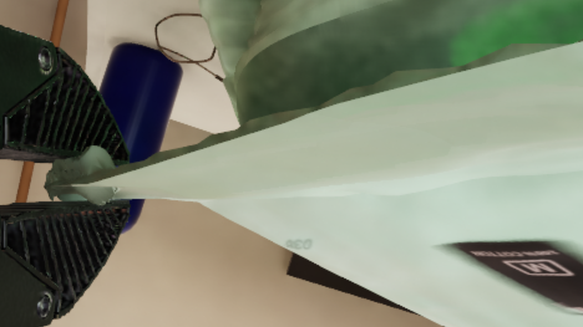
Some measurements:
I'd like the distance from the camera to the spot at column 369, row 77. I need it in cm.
16.4 cm
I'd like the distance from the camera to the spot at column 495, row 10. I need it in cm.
12.6 cm
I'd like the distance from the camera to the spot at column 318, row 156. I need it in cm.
10.9 cm
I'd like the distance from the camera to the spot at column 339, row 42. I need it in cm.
15.8 cm
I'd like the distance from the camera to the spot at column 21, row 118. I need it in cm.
13.9 cm
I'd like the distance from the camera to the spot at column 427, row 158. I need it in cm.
10.3 cm
